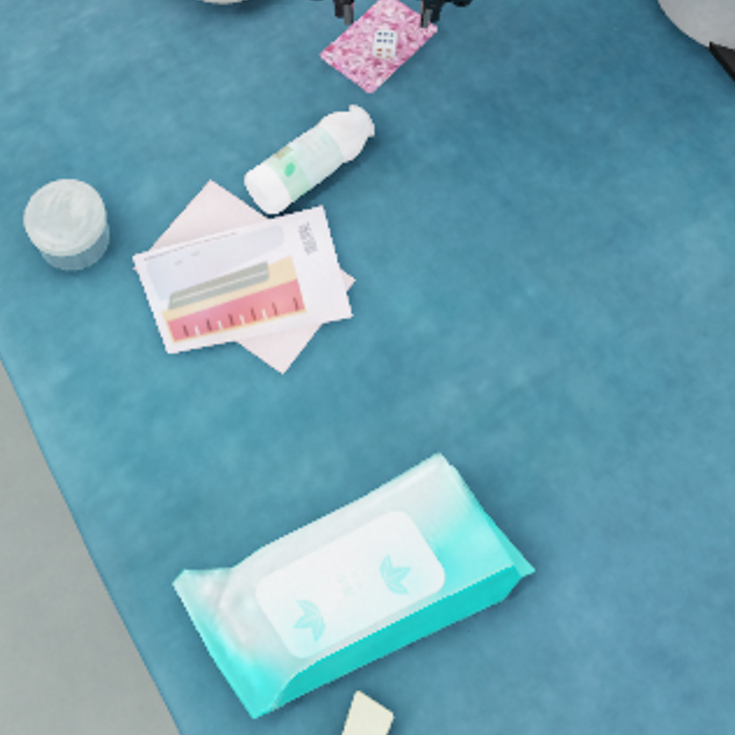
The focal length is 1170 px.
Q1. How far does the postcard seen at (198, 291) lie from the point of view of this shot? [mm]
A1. 840 mm

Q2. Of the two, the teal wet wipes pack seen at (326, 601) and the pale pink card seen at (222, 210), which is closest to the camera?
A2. the teal wet wipes pack

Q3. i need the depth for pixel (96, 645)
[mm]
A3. 1463 mm

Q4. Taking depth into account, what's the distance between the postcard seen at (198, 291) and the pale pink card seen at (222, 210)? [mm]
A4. 70 mm

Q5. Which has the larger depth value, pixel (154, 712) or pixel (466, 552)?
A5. pixel (154, 712)

